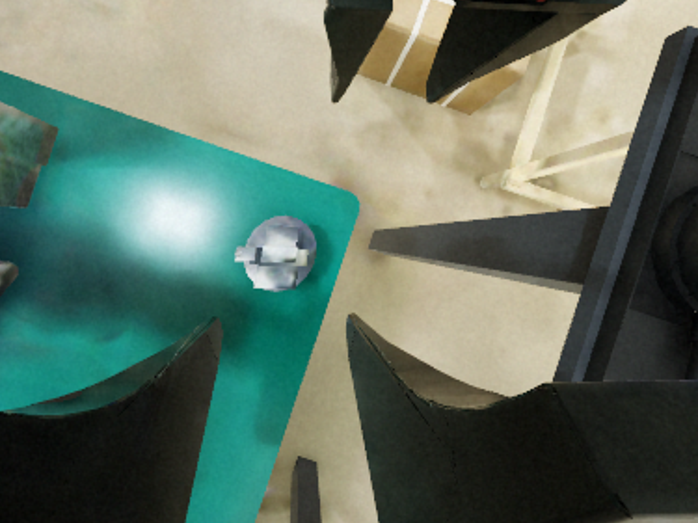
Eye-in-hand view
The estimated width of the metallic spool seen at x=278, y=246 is 3.5cm.
